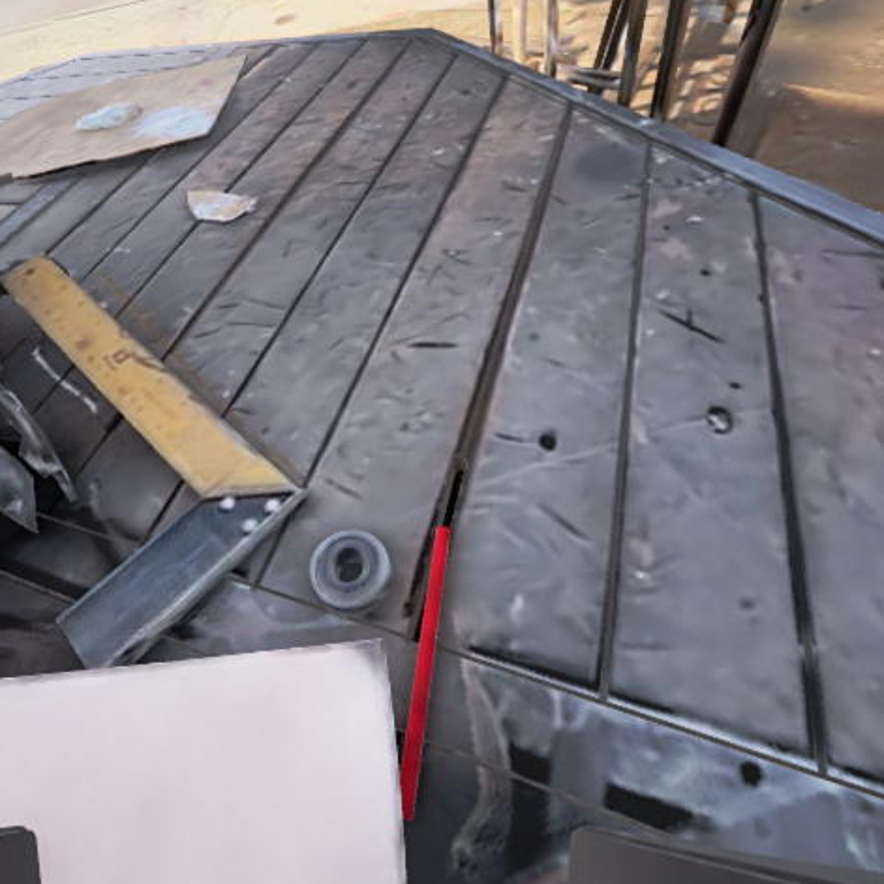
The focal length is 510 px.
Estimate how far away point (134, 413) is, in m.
0.314
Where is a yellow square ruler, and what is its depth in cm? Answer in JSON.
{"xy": [239, 515], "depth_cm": 26.5}
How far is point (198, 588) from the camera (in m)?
0.247
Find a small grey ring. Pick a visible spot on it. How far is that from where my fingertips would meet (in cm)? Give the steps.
Where the fingertips would meet: pixel (304, 859), depth ≈ 7.2 cm
Small grey ring: pixel (372, 573), depth ≈ 23.9 cm
Ahead = object depth - fingertip depth = 23.9 - 7.2 = 16.7 cm
Right of the fingertips ≈ 0.6 cm
Down from the fingertips ≈ 0.7 cm
Straight-line distance = sqrt(ahead^2 + right^2 + down^2) = sqrt(16.7^2 + 0.6^2 + 0.7^2) = 16.7 cm
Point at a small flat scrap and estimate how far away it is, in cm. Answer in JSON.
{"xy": [224, 211], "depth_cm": 47.2}
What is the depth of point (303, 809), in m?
0.127
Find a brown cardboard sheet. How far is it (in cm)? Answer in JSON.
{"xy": [60, 126], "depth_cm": 66.9}
